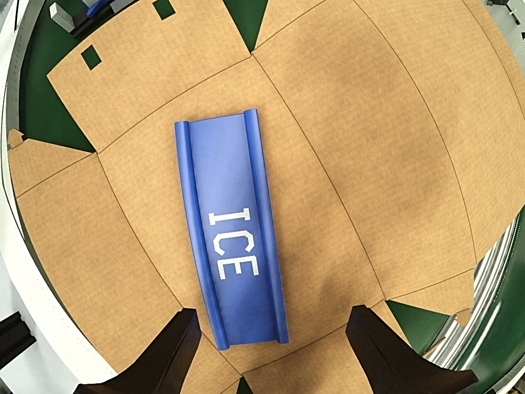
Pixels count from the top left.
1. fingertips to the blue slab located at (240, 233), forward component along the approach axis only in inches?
2.4 in
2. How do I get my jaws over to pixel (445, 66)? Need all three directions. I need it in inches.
right by 5.5 in; up by 6.3 in; forward by 2.2 in
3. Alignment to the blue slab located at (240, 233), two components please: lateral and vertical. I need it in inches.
left by 0.9 in; up by 0.8 in
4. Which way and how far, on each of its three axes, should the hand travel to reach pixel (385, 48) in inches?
right by 3.2 in; up by 6.3 in; forward by 2.3 in
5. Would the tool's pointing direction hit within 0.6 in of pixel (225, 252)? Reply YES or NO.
NO
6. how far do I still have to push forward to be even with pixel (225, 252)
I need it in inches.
2.3 in
